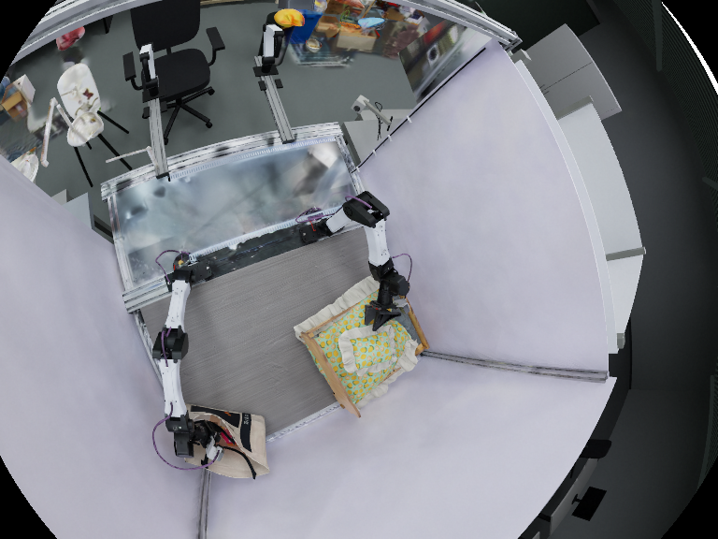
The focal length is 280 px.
Q1. Identify whichever of the wooden pet bed at pixel (326, 365) and the spot at pixel (343, 298) lies farther from the camera.
A1. spot at pixel (343, 298)

Q2. farther from camera: the spot at pixel (213, 321) or the spot at pixel (360, 121)?
A2. spot at pixel (360, 121)

Q3. Give me the range from the camera to the spot at pixel (240, 314). (in m)
A3. 1.052

Q4. How far does the camera sit from the spot at pixel (372, 389) (m)?
A4. 1.151

Q5. What is the distance between the camera and the small green lemon print pillow at pixel (357, 342) (m)?
A5. 1.036

Q6. Give me the depth of the spot at pixel (294, 378). (in m)
A6. 1.106

